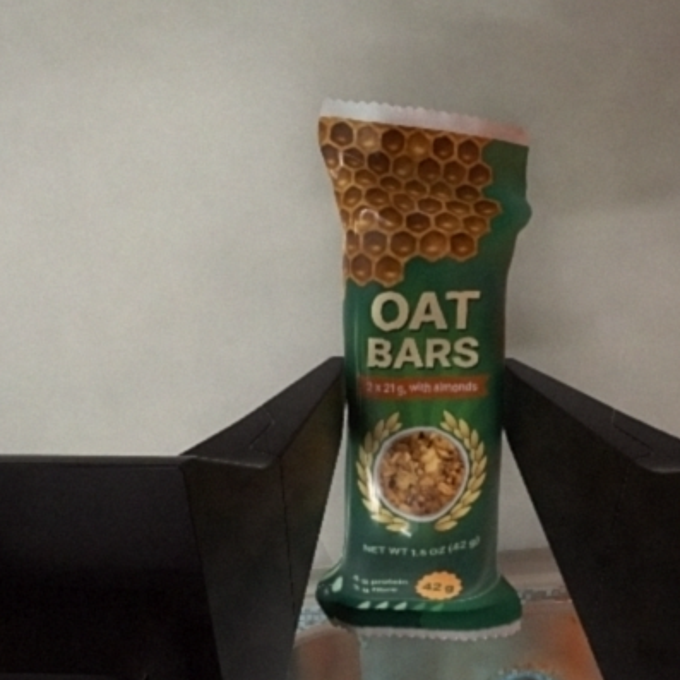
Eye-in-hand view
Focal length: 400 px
### Find the depth of the green bar at 422,317.
0.090 metres

### Measured from the camera, is the spot at 196,230 farther than the spot at 641,461?
yes

### Tell me how far into the scene the spot at 314,189 sits, measured from the camera.
0.164 metres

### How much distance separates the camera from the spot at 285,156?
0.161 metres

